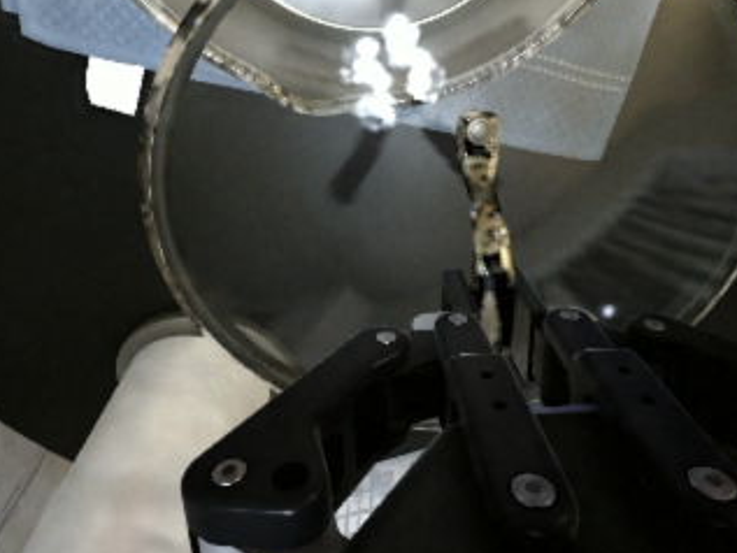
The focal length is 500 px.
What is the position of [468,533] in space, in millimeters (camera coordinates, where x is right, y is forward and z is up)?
(15, 73, -35)

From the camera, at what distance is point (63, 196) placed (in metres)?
0.391

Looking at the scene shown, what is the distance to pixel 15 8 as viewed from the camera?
1.007 ft

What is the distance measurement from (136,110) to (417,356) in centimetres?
31.7

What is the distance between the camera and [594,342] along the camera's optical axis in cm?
11.1

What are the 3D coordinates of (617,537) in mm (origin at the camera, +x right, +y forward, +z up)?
(35, 71, -35)

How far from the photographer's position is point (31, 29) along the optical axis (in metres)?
0.310

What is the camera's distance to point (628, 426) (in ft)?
0.269

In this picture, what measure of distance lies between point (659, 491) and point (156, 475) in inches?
13.79

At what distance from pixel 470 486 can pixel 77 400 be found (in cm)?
55.3

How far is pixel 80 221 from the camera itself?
1.328 feet

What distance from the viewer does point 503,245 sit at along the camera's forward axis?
140 mm

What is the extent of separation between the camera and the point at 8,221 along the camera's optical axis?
0.406m

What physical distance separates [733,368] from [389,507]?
7.7cm

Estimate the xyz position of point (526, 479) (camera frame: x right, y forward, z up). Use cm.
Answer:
(2.3, 7.2, -2.8)

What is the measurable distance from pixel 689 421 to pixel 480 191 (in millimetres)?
86

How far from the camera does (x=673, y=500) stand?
2.74 inches
